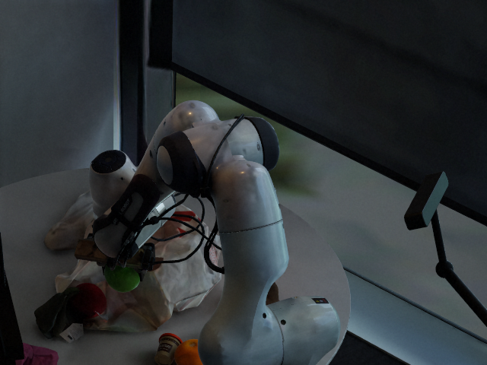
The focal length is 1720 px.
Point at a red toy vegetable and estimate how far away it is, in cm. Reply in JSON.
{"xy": [94, 301], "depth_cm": 360.9}
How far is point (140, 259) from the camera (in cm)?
336.9
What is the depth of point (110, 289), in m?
3.754
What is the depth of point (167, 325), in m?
3.661
